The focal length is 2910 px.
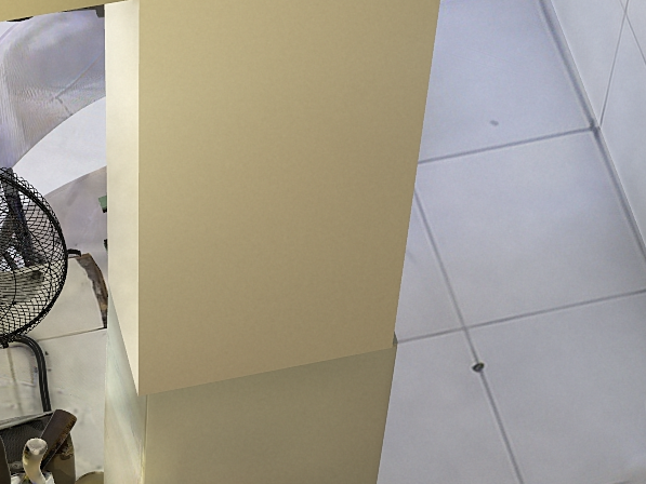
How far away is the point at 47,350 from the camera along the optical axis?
452.2 centimetres

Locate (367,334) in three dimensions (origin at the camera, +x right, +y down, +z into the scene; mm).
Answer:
(55, 115, 3631)

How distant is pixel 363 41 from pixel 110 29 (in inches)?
11.73

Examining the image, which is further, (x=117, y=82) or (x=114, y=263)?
(x=114, y=263)

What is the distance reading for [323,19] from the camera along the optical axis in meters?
3.071

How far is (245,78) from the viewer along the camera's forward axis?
3121mm

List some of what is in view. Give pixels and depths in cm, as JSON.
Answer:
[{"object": "curved cylinder", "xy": [30, 453], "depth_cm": 410.8}]

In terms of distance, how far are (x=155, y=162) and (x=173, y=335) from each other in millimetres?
369

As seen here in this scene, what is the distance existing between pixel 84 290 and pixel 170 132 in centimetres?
145.0

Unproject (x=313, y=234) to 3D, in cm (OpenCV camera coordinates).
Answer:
(-1.1, -0.8, 341.1)

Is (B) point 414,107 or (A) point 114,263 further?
(A) point 114,263

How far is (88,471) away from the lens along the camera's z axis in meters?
4.406

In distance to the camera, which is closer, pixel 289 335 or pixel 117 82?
pixel 117 82

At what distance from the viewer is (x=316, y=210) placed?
3.369 metres

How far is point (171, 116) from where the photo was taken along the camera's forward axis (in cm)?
314.3

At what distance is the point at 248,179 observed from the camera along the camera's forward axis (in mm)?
3282

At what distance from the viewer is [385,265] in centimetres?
350.7

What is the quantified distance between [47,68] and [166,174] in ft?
5.861
